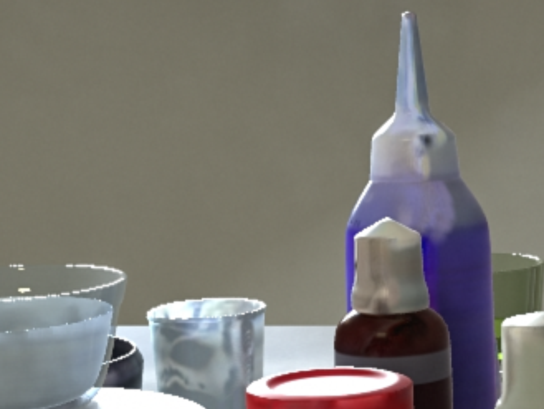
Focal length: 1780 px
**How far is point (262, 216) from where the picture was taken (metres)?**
Looks like 2.28 m.

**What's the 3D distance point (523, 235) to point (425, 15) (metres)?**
roughly 0.30 m

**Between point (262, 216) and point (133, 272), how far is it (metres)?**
Just about 0.19 m.

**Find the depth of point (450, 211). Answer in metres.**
0.56 m from the camera.

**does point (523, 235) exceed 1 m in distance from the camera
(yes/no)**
Yes

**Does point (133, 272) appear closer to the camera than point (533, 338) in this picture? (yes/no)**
No

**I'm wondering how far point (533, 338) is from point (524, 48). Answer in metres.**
Somewhere around 1.86 m.

